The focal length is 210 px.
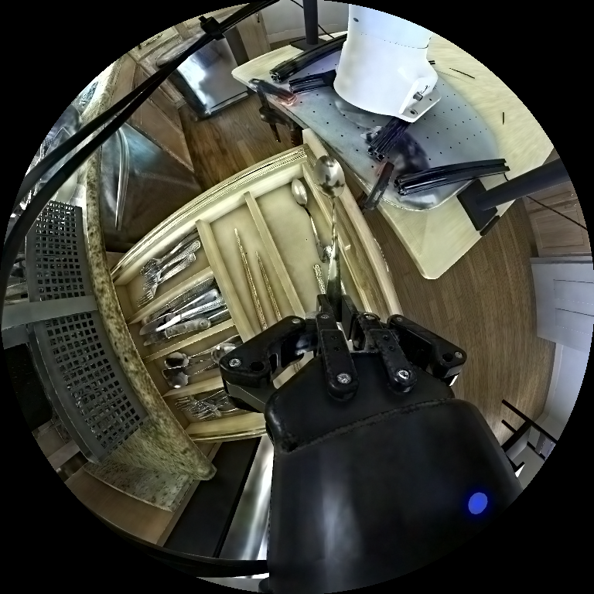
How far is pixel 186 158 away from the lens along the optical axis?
92.8 centimetres

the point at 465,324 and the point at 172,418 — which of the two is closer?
the point at 172,418

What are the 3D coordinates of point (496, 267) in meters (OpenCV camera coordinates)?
(1.476, -0.215, 1.001)

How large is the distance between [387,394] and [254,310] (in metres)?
0.288

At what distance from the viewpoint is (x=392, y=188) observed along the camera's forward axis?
28.1 cm

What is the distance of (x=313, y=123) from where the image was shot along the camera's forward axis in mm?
278

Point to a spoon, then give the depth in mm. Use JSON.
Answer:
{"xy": [326, 182], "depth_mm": 183}

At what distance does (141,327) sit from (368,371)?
487 millimetres

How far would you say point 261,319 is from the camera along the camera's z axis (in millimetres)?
335

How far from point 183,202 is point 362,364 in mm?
937

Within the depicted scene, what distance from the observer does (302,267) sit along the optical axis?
0.333 metres

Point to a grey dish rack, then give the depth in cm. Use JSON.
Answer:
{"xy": [79, 309], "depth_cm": 20.4}

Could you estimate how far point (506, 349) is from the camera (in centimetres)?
104.1

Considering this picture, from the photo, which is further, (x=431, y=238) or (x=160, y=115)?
(x=160, y=115)

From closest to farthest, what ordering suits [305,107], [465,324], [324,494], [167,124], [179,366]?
[324,494]
[305,107]
[179,366]
[167,124]
[465,324]

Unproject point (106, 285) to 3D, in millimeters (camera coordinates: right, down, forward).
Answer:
(-353, -22, 264)

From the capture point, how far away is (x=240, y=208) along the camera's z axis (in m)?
0.333

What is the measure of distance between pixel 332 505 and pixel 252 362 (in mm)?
67

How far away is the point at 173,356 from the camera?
0.367m
